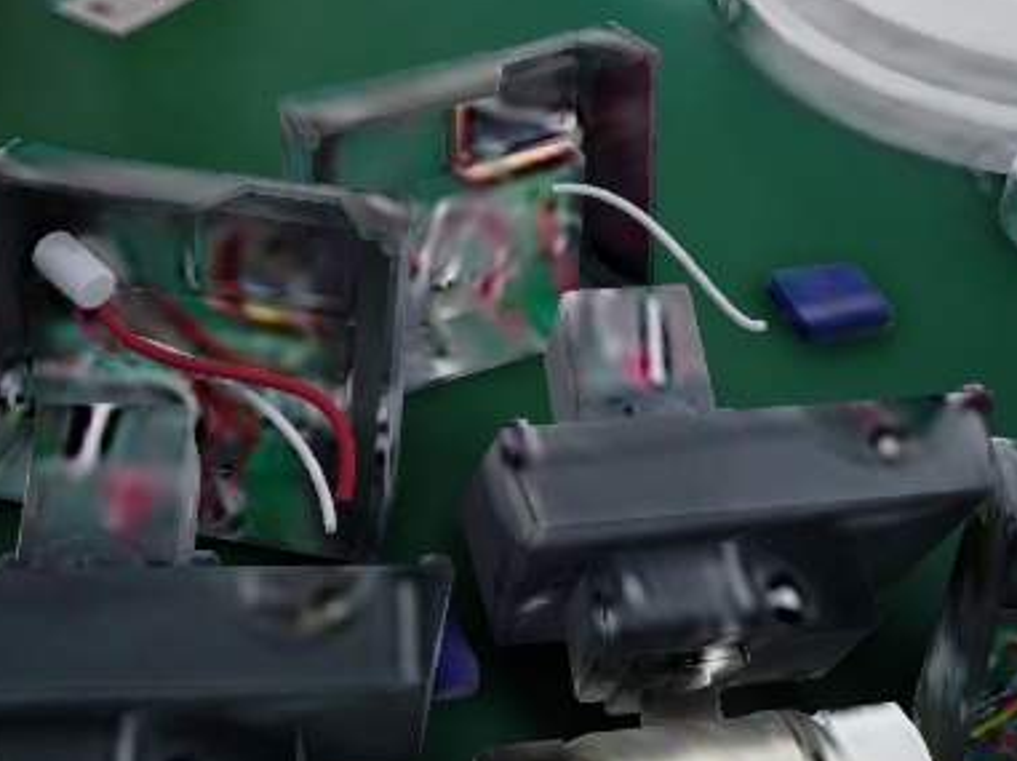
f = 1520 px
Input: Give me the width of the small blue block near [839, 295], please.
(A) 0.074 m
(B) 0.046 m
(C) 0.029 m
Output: C
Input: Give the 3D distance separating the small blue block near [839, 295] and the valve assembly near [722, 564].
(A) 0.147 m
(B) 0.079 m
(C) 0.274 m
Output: A
